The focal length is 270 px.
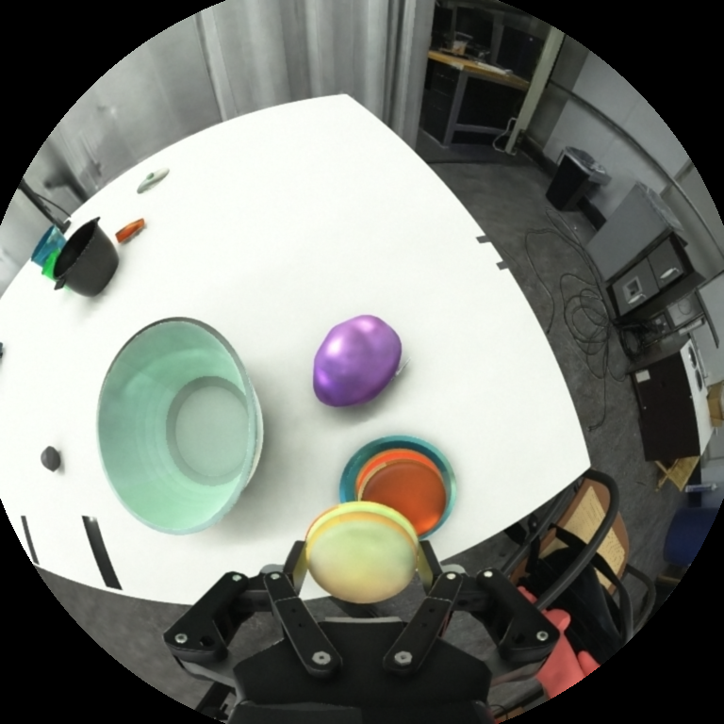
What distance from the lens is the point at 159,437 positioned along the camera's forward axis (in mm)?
204

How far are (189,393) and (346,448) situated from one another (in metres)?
0.168

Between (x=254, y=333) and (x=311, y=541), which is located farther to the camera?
(x=254, y=333)

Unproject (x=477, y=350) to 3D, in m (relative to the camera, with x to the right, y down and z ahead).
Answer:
(0.117, -0.012, 0.252)

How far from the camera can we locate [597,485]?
496mm

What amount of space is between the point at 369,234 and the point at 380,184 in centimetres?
11.1

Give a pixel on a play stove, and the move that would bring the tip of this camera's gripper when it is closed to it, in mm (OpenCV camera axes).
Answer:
(655, 396), offset (1658, 74, 687)

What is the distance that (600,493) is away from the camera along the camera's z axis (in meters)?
0.489

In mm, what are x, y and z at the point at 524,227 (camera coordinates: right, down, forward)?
(1057, -873, 1354)

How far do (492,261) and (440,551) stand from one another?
32.4 cm

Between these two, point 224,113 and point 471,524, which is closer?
point 471,524

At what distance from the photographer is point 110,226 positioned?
1.077 ft

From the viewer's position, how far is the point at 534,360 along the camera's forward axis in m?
0.249

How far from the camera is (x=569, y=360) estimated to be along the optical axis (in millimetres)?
1086

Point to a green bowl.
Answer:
[207,442]

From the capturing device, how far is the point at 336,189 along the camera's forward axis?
0.322 m

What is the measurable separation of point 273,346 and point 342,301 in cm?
8.3

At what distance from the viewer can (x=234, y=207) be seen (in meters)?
0.314

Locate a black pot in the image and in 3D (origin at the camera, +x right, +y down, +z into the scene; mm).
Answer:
[90, 268], at (-404, -139, 229)

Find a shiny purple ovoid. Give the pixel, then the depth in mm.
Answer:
(347, 355), 180 mm

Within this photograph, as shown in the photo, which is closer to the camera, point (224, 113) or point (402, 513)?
point (402, 513)
